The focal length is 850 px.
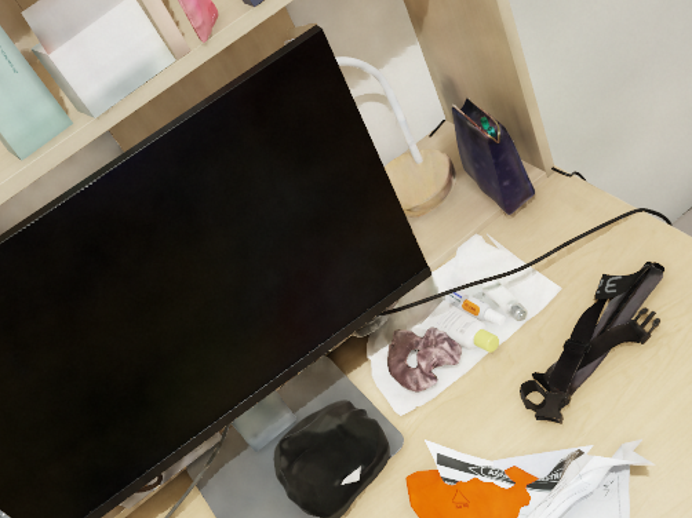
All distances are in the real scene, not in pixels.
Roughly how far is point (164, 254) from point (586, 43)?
3.409 ft

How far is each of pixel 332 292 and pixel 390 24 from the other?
1.787 ft

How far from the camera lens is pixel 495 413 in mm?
1047

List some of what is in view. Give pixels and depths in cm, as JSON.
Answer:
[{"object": "black monitor", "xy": [236, 226], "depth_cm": 85.2}, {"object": "desk lamp", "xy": [436, 174], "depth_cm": 133.4}, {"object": "black cloth", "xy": [334, 480], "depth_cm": 99.4}, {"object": "white box", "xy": [86, 22], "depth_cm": 83.5}]

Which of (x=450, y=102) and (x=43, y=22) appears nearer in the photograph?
(x=43, y=22)

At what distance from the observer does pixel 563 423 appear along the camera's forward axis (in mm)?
1004

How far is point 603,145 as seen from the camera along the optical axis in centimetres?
172.6

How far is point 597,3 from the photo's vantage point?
1535mm

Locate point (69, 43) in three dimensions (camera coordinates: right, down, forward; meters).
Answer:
(-0.271, -0.211, 0.836)

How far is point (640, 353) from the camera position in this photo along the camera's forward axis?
1030 millimetres

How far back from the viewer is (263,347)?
94.8 centimetres

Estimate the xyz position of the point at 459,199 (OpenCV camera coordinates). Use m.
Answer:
(0.176, -0.093, 1.316)

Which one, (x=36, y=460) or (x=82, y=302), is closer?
(x=82, y=302)

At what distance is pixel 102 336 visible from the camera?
83.8cm

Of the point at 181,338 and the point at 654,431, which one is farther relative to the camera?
the point at 654,431

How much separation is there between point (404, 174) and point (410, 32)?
222mm

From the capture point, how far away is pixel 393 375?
3.664 ft

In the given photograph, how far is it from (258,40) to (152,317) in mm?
508
